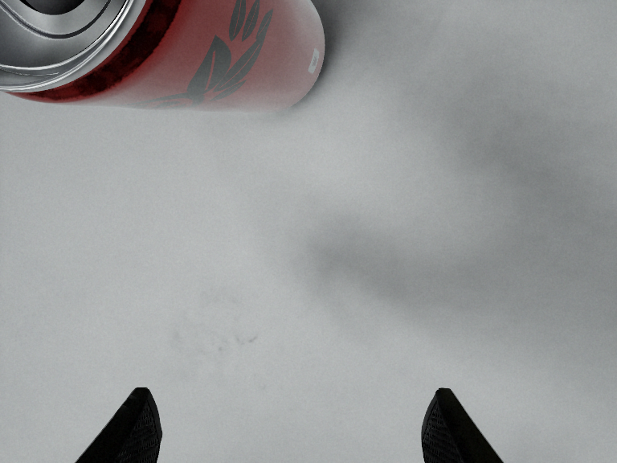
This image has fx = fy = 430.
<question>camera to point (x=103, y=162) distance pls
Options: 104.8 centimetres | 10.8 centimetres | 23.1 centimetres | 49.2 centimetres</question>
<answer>23.1 centimetres</answer>
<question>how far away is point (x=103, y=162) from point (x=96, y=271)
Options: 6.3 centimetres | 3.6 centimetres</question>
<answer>6.3 centimetres</answer>
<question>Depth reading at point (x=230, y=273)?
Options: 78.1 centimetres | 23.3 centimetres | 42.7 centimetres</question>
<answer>23.3 centimetres</answer>
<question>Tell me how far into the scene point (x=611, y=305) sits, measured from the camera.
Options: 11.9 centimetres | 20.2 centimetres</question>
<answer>20.2 centimetres</answer>
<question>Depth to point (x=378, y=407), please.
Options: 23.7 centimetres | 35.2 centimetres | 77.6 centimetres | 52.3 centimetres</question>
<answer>23.7 centimetres</answer>
